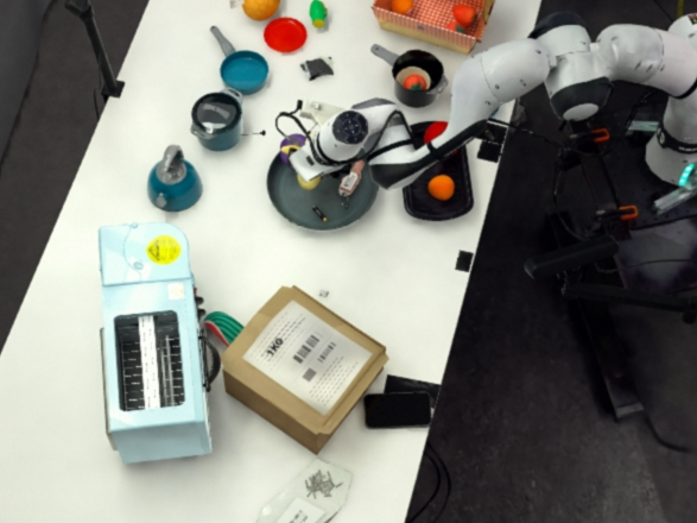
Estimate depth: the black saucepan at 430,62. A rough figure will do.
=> Close to 3.3 metres.
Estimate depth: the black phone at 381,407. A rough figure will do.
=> Close to 3.0 metres.
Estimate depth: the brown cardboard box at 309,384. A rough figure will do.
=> Close to 2.9 metres.
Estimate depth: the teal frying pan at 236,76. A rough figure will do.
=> Close to 3.4 metres.
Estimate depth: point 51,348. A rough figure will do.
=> Close to 3.1 metres.
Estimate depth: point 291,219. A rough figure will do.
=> Close to 3.2 metres.
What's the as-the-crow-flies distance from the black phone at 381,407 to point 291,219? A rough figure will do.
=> 0.5 metres
